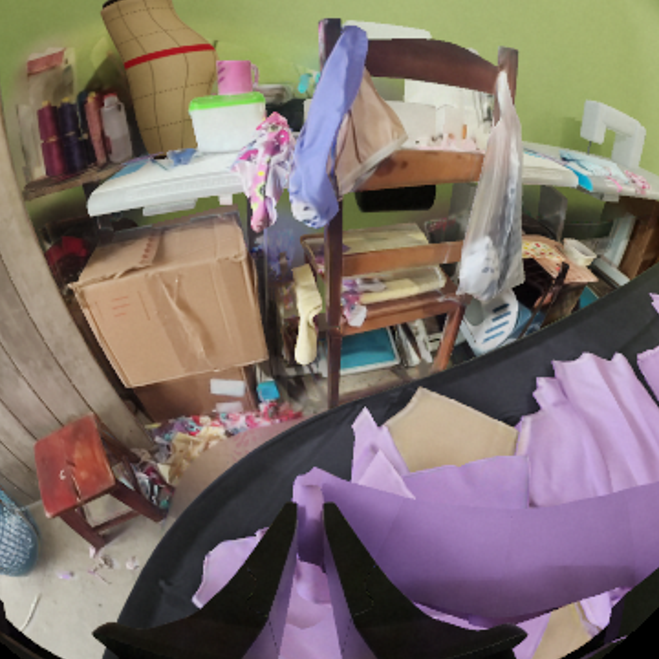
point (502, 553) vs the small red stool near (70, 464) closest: point (502, 553)
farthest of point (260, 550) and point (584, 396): point (584, 396)
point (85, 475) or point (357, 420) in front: point (357, 420)
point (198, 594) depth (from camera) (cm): 11
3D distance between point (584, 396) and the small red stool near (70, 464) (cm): 88
